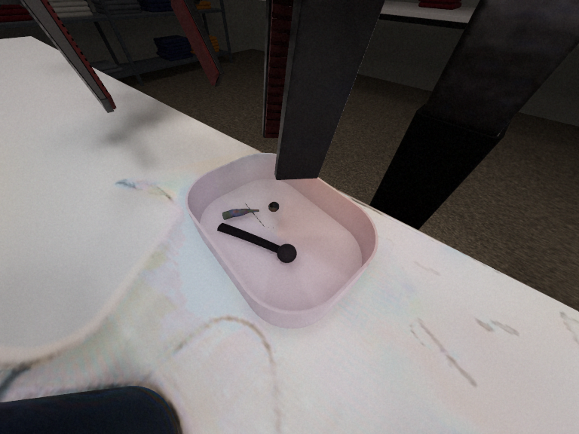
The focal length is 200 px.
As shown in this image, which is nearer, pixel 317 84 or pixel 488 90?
pixel 317 84

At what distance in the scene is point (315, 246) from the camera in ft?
0.502

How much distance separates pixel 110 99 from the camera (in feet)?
0.475

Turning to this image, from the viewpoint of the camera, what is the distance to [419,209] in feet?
1.730

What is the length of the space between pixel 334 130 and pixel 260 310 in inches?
3.71

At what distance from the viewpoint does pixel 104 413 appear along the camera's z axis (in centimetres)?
6.3

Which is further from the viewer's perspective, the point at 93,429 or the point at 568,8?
the point at 568,8

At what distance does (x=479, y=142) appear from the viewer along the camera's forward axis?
1.220ft

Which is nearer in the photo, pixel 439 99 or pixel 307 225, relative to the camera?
pixel 307 225

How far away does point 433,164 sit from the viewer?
0.446m

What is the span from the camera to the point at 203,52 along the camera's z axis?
178 millimetres

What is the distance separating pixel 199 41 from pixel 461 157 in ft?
1.615

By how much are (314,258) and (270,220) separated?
0.164 ft

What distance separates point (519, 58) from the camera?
0.296 m

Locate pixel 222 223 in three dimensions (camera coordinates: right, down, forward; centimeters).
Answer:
(-5.5, 0.5, 15.9)

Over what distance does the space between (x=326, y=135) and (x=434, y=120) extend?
45.4 cm

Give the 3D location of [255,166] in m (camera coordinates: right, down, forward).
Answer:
(-0.032, -0.047, 0.182)
